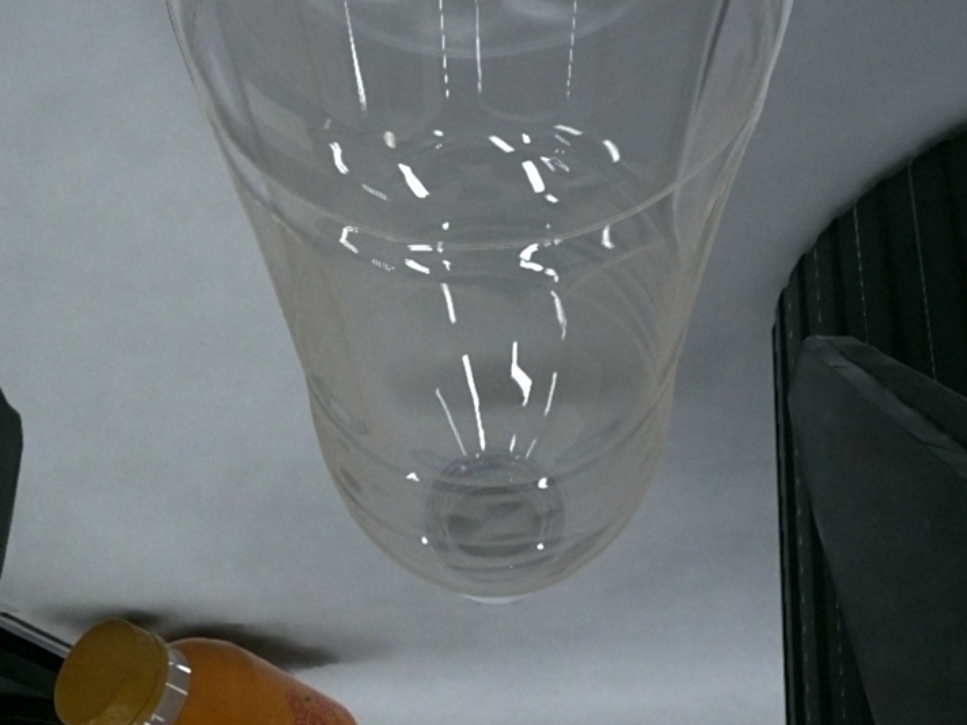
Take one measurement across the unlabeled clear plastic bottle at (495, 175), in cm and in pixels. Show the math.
Actual size: about 5.1 cm
Opposite edges: (227, 175), (735, 175)
Apparent size = 735 - 227 = 508 px
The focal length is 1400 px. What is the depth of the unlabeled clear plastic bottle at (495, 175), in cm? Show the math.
Depth = focal length * actual size / apparent size = 1400 * 5.1 / 508 = 14.1 cm
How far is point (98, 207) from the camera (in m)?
0.24
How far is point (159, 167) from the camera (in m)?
0.23
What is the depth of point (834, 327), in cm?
23.6
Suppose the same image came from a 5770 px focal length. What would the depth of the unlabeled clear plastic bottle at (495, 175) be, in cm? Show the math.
Depth = focal length * actual size / apparent size = 5770 * 5.1 / 508 = 57.9 cm
